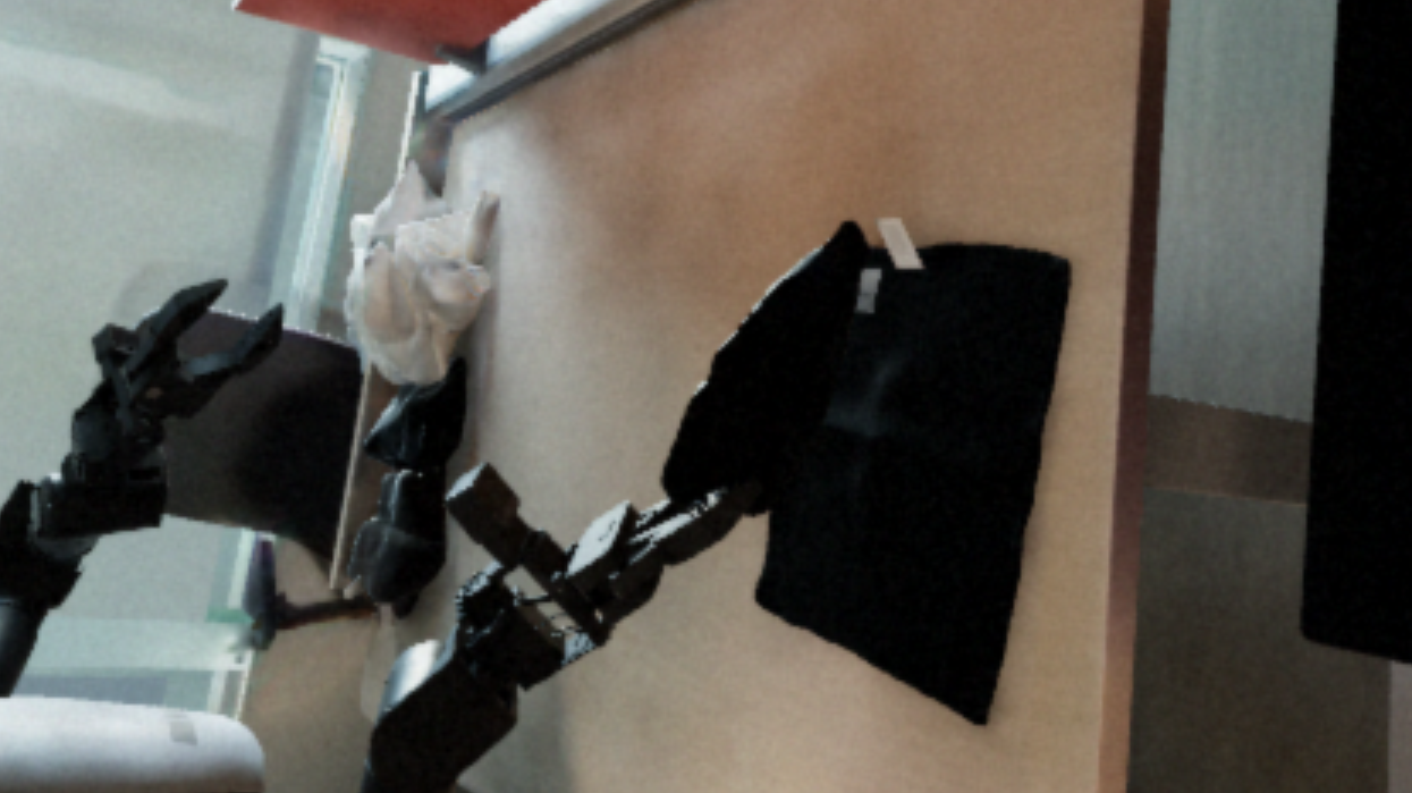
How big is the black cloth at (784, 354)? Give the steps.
True span ≈ 23.4 cm
Endpoints: (717, 489), (851, 221)
Span in pixels = √((851 - 717)² + (489 - 221)²) = 300 px
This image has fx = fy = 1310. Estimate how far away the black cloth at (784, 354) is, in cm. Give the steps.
Depth = focal length · true span / span in pixels = 1310 · 23.4 / 300 = 102.2 cm
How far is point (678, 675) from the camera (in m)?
1.221
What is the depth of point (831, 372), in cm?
98.3
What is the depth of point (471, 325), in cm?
191.1
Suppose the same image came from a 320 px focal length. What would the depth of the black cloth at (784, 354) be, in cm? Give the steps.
Depth = focal length · true span / span in pixels = 320 · 23.4 / 300 = 25.0 cm
